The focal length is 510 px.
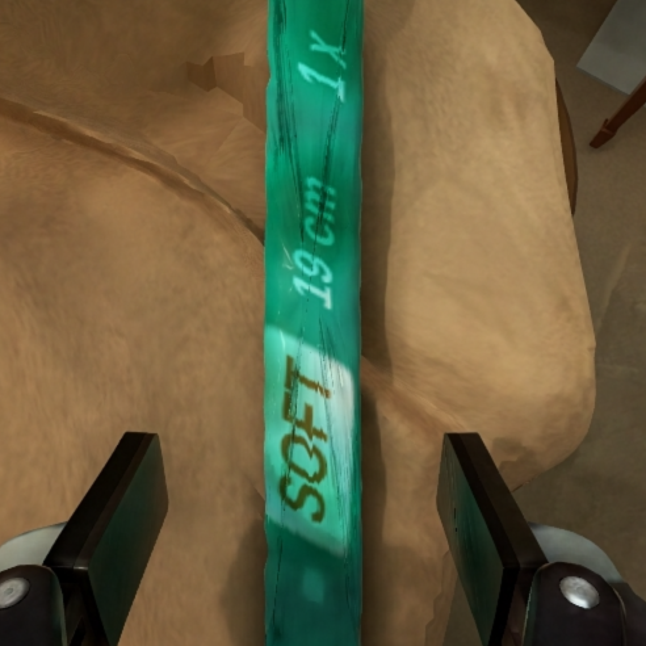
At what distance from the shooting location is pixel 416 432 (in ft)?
0.526

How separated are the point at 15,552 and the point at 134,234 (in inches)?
5.22

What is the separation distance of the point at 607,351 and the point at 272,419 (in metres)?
1.014

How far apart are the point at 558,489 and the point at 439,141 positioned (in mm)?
907

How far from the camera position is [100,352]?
168mm

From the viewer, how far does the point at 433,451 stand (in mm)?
159

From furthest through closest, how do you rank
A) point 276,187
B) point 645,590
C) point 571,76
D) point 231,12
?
point 571,76 > point 645,590 > point 231,12 > point 276,187

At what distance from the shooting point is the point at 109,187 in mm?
198

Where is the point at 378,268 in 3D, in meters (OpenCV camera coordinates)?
(0.019, -0.018, 0.176)

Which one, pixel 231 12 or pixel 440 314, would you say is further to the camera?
pixel 231 12

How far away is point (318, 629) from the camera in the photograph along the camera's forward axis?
5.55 inches

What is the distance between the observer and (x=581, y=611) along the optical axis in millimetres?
65

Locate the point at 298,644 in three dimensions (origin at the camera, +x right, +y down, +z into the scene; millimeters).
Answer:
(-7, 92, 141)

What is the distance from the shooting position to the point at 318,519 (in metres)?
0.142

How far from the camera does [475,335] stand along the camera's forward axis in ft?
0.536

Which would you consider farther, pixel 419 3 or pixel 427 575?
pixel 419 3

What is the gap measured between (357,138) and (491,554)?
118 mm
